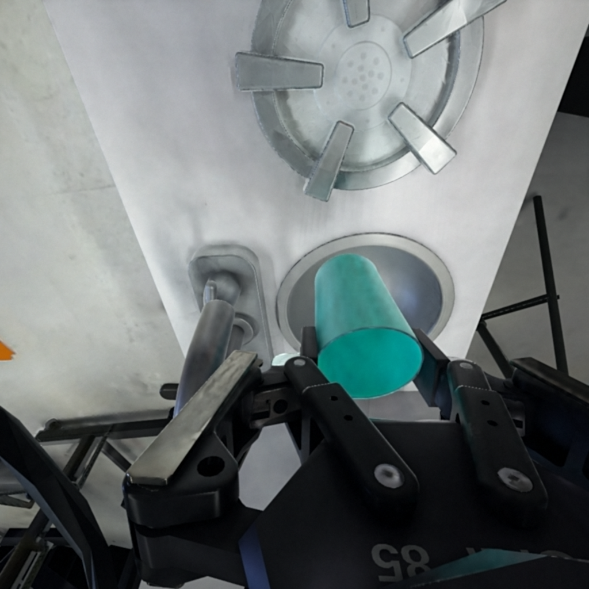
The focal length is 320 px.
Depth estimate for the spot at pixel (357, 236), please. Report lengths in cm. 25.3 cm.
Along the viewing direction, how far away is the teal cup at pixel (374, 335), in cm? 18.0 cm.
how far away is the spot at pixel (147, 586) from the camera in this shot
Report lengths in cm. 24.8 cm.
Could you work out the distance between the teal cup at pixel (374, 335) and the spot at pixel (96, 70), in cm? 23.2 cm.
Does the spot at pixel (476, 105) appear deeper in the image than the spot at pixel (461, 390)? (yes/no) Yes.
